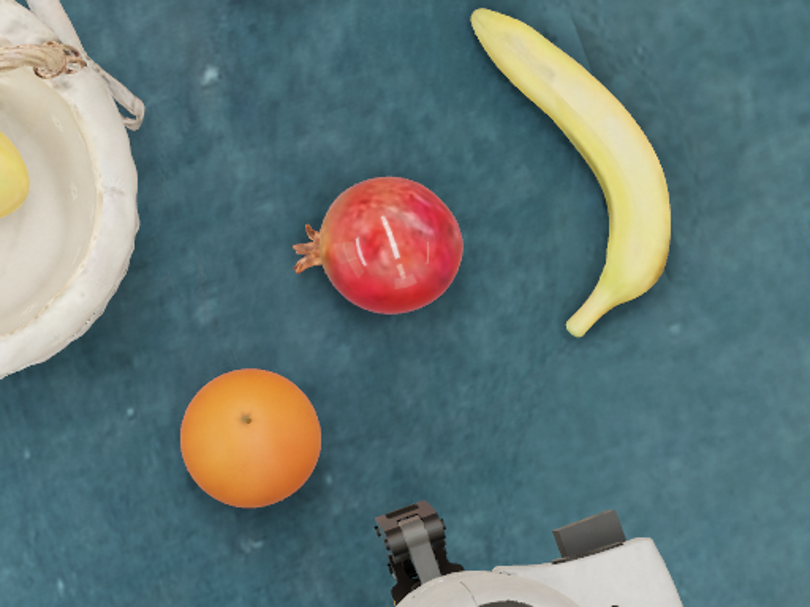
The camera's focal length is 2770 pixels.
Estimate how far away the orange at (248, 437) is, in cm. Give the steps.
Real span ≈ 7.8 cm
Edges: (180, 437), (321, 437)
Span in the image = 321 − 180 = 141 px
Distance = focal length × real span / span in the image = 2770 × 7.8 / 141 = 153.2 cm
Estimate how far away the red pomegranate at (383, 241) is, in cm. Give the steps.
Real span ≈ 8.1 cm
Edges: (327, 211), (453, 279)
Span in the image = √((453 − 327)² + (279 − 211)²) = 143 px
Distance = focal length × real span / span in the image = 2770 × 8.1 / 143 = 156.9 cm
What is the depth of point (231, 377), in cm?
154.5
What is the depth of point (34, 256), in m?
1.59
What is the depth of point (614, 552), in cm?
110.6
